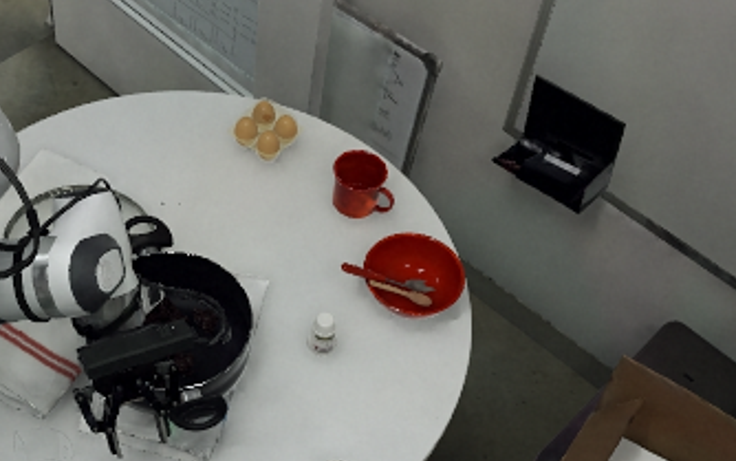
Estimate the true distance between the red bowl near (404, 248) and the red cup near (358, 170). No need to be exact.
0.2 meters
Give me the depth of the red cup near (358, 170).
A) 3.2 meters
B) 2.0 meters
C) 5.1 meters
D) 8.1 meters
B
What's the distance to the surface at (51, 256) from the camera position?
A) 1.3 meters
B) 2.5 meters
A
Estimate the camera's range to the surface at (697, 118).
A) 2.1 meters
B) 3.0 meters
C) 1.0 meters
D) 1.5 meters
A
